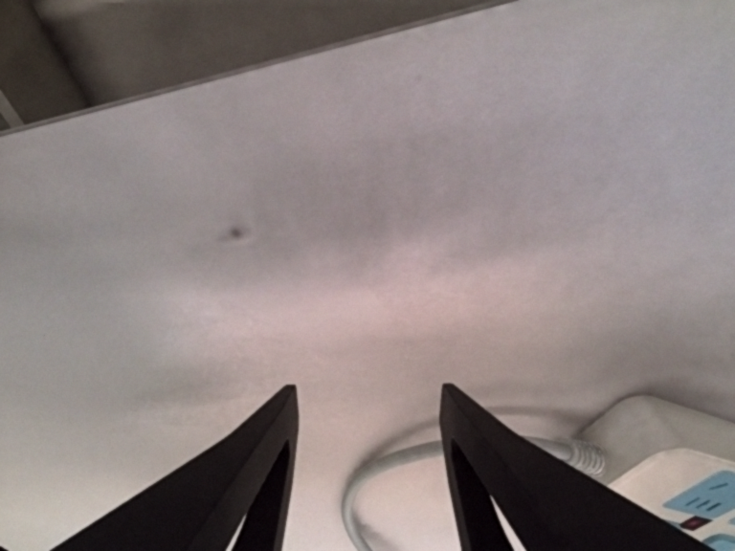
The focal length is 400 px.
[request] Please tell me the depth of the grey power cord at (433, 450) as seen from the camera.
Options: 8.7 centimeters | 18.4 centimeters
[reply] 18.4 centimeters
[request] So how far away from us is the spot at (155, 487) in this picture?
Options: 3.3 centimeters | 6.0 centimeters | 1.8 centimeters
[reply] 6.0 centimeters
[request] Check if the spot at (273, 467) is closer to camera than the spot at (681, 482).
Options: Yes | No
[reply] Yes
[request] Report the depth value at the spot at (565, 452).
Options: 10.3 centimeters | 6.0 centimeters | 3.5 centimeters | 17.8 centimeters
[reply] 17.8 centimeters
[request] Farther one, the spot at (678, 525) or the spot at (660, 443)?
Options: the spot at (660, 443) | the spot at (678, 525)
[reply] the spot at (678, 525)
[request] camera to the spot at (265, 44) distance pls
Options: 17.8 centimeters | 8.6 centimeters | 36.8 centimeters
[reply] 17.8 centimeters
